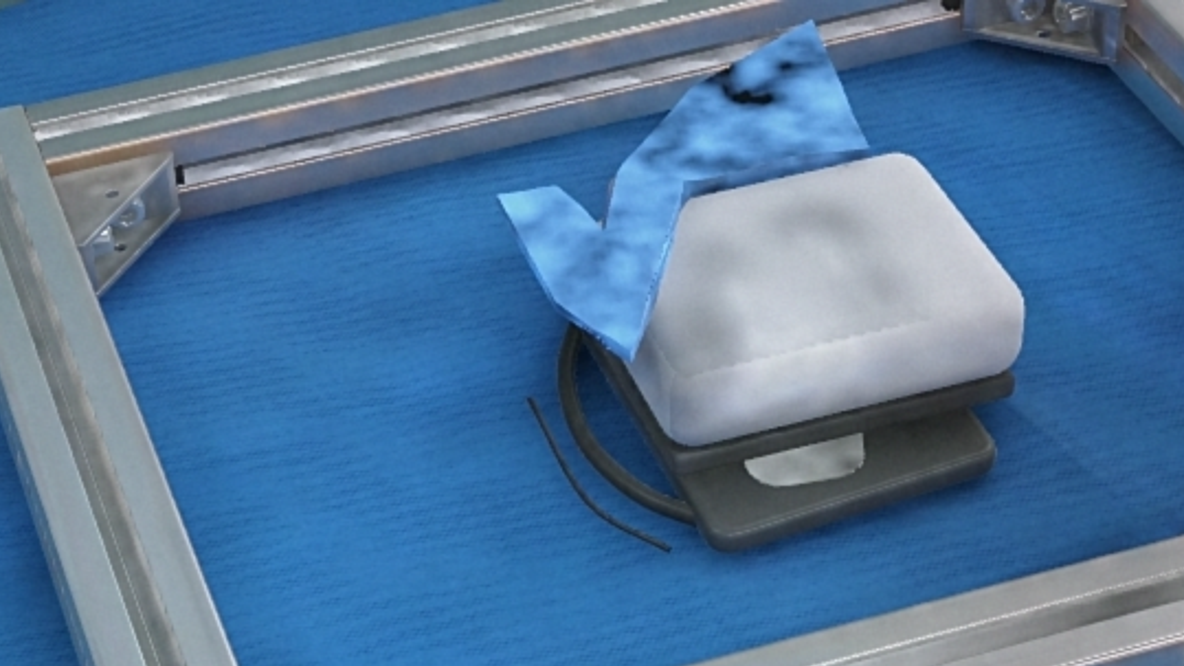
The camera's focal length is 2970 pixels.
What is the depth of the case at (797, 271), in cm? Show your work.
Actual size ≈ 9.2 cm
Endpoints: (615, 373), (942, 190)
Size in the image = sqrt((942 - 615)^2 + (373 - 190)^2) = 375 px
Distance = focal length * actual size / size in the image = 2970 * 9.2 / 375 = 72.9 cm
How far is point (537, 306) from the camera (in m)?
0.78
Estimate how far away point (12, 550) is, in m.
0.72
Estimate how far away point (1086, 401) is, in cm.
73.3
